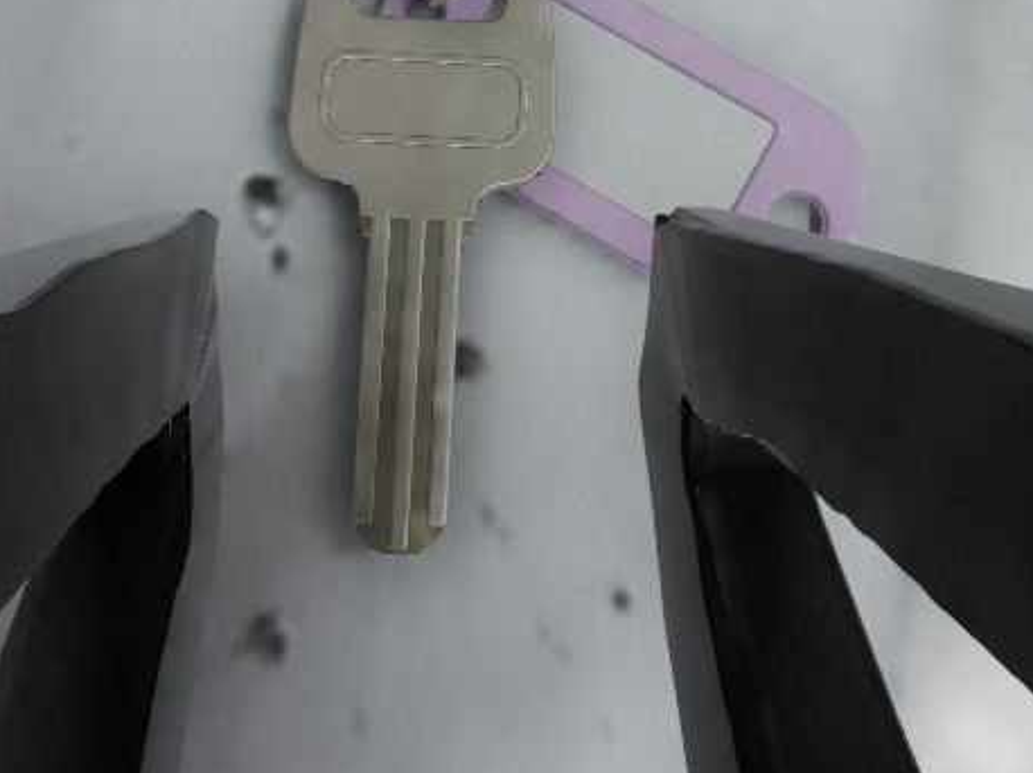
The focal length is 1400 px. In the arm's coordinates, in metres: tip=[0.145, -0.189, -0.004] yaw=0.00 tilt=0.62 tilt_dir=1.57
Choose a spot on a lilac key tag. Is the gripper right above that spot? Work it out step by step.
Lilac key tag: pixel (416, 107)
Going straight down, the gripper lands at: (428, 342)
Gap right in the image ~ -0.001 m
Gap up in the image ~ 0.021 m
Image right, in the arm's axes = (cos(yaw), sin(yaw)) = (cos(0.00), sin(0.00)) = (1.000, 0.000)
Image up, in the arm's axes = (-sin(yaw), cos(yaw)) = (0.000, 1.000)
Move = gap right * image right + gap up * image up = -0.001 * (1.000, 0.000) + 0.021 * (0.000, 1.000) = (-0.001, 0.021) m
New position = tip + move = (0.145, -0.189) + (-0.001, 0.021) = (0.144, -0.168) m
Distance to move = sqrt((-0.001)**2 + 0.021**2) = 0.021 m
Lined up (within 0.02 m)? 0.021 >= 0.02, so no
